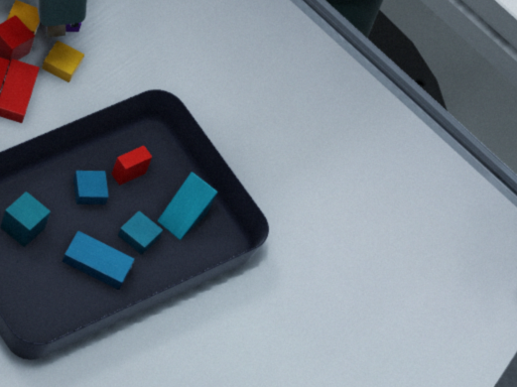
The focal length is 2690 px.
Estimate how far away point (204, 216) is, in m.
2.485
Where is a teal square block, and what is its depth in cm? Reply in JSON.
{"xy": [133, 234], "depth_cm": 243.9}
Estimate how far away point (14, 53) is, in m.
2.518
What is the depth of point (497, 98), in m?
3.610
